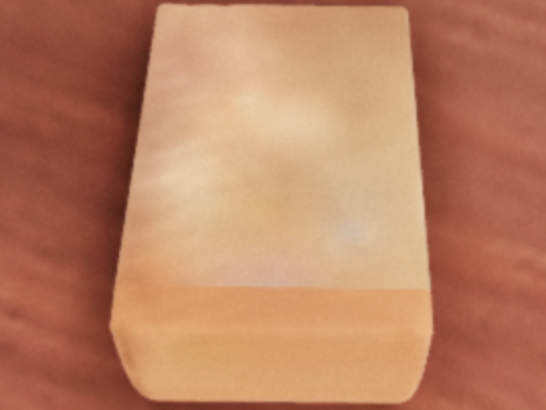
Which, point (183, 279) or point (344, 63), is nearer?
point (183, 279)

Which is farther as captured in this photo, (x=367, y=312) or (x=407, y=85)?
(x=407, y=85)

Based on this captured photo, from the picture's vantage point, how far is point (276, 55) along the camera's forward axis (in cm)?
16.6

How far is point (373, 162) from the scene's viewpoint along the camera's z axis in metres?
0.152

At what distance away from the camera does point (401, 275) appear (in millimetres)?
140

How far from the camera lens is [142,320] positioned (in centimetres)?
13.7

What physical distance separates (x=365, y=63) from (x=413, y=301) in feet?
0.135

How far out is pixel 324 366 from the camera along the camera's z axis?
0.143 m

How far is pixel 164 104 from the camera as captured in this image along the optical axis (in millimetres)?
160

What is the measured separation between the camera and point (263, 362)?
0.142 metres

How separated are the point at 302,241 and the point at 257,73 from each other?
0.030 meters

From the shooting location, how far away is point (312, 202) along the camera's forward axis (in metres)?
0.148

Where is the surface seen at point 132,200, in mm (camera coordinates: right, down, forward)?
(-18, -1, 149)

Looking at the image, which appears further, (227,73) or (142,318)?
(227,73)

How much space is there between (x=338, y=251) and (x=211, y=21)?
0.150 feet

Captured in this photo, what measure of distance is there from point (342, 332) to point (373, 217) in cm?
1.8

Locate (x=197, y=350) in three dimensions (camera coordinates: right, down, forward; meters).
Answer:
(-0.009, 0.017, 0.140)
